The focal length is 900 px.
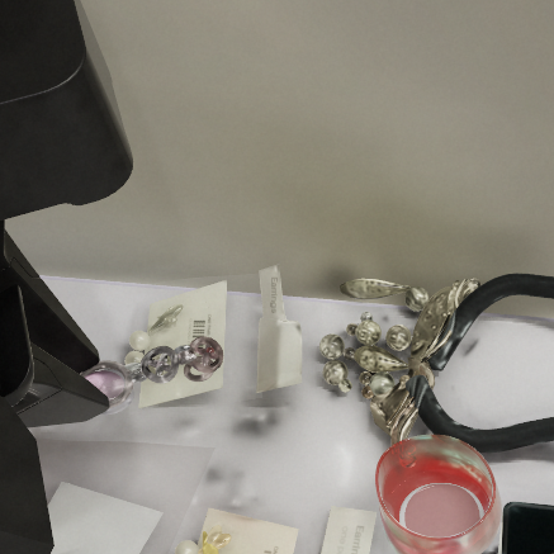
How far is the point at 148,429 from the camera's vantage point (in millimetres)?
352

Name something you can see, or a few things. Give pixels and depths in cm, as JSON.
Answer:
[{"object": "black cord necklace", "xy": [387, 410], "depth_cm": 33.6}, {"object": "red clear cup", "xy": [424, 543], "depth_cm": 28.3}]

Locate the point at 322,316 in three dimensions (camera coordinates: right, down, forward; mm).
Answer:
(19, 17, 379)

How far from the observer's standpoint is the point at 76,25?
0.193m

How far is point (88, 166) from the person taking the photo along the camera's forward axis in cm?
20.0

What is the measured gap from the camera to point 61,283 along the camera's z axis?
40.6 cm

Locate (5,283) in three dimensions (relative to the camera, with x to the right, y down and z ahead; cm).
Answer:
(-7.5, 0.3, 27.3)

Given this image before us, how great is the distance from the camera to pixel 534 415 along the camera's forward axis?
336 millimetres

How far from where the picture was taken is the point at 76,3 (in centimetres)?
20.2

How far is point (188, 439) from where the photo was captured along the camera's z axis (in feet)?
1.139

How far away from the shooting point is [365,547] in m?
0.303

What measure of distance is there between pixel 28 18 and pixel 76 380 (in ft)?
0.376
